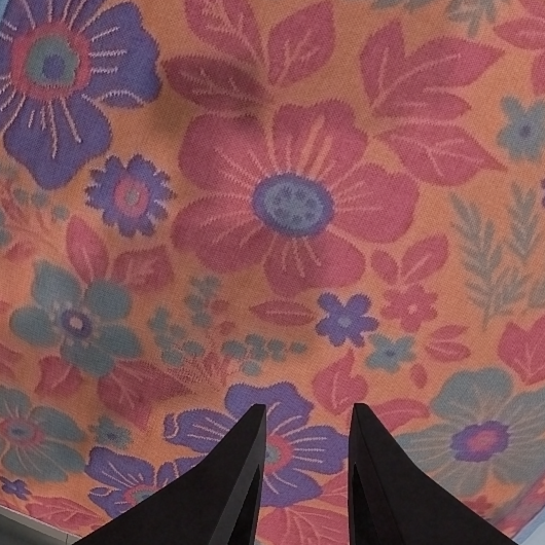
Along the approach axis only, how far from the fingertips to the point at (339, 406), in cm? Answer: Approximately 13.0cm.
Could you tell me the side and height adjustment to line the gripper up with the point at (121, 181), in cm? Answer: 9.6cm left and 2.9cm up.
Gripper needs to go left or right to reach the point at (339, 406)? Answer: Right, as far as I can tell.
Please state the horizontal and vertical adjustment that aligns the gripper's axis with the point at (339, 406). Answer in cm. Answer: The gripper should go 1.4cm right and 11.2cm down.
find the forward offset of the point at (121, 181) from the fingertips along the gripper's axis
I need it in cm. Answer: The point at (121, 181): 12.3cm.
